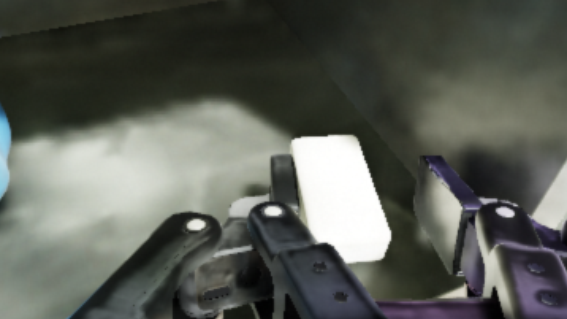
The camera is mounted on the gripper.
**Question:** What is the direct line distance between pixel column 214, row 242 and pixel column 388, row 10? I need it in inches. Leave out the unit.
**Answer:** 4.4

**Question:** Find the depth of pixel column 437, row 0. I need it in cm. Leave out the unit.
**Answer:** 15.2

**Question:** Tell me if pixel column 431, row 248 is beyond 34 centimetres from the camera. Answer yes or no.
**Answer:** No.

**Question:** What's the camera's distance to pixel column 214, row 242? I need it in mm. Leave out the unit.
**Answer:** 111

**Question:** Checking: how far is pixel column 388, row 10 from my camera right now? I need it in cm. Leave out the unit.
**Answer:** 17.6

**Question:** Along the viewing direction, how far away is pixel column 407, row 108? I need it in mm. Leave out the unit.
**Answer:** 183

